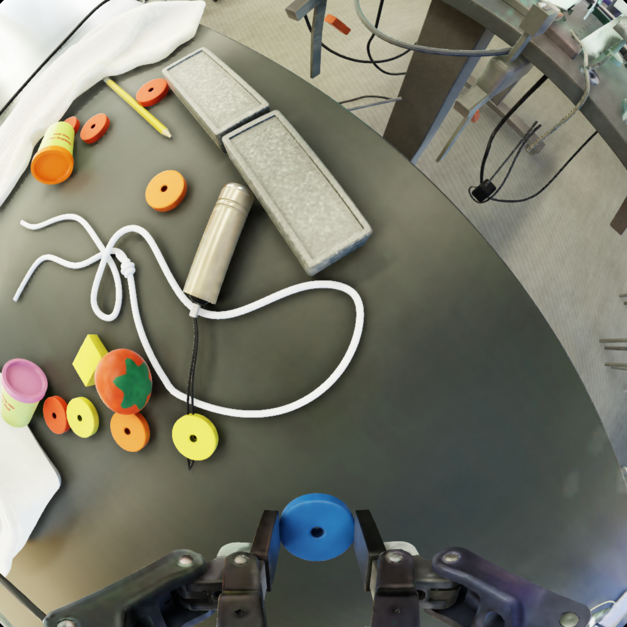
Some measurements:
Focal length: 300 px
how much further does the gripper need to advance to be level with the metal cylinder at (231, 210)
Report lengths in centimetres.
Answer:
roughly 5 cm
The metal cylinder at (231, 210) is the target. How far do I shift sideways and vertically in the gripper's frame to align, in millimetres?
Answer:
58 mm to the left, then 179 mm up
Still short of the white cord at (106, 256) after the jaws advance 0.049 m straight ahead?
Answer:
yep
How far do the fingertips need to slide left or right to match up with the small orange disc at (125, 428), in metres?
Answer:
0.15 m to the left
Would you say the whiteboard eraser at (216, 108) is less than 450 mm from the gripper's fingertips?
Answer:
yep
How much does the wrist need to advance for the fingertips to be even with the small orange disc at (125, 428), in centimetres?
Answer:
roughly 8 cm
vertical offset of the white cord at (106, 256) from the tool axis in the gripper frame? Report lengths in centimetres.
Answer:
16 cm up
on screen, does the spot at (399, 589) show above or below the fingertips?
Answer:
below
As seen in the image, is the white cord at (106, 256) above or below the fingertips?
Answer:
above
